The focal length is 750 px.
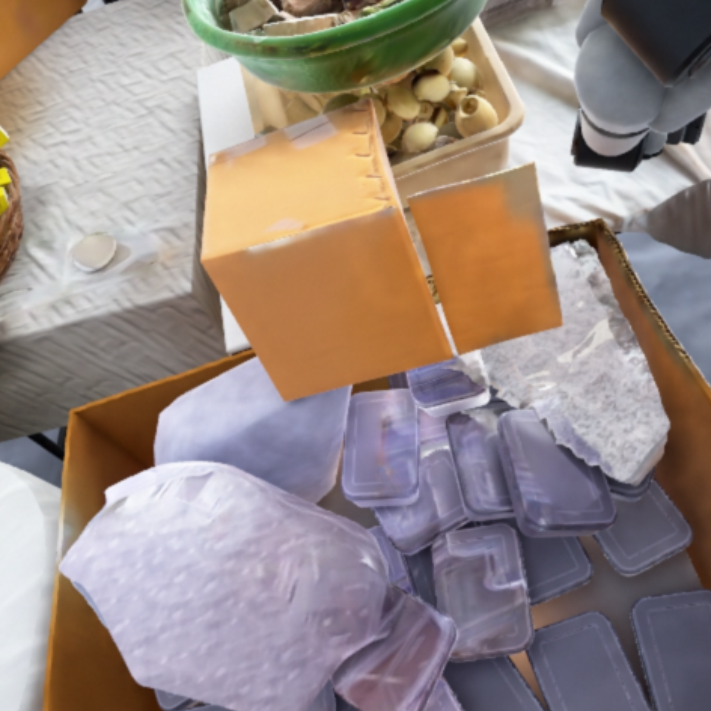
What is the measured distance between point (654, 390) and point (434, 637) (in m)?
0.331

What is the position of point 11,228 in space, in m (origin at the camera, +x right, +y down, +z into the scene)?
(-0.550, -0.203, 1.211)

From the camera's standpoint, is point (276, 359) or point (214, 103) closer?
point (276, 359)

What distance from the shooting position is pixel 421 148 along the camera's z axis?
963mm

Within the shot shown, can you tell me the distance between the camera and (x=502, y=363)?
2.841ft

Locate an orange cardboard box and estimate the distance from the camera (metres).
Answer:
[357, 268], 0.687 metres

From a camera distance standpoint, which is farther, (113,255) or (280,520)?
(113,255)

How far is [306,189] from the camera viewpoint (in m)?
0.731

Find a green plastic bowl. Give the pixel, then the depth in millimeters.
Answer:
(368, 41), 830 millimeters

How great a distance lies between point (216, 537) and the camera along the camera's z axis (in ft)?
2.393

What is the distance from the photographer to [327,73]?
872 millimetres

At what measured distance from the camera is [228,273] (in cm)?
67.7

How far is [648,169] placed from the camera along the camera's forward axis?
0.937 meters

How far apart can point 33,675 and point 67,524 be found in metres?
0.183

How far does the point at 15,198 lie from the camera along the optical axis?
3.963 ft

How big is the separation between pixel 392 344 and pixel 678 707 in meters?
0.451

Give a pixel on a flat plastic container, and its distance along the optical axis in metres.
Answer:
(683, 696), 0.724 metres

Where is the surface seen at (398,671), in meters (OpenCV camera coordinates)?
(0.043, 0.313, 0.733)

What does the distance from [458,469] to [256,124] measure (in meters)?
0.547

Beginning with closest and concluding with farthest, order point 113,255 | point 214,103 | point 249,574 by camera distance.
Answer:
point 249,574 → point 113,255 → point 214,103
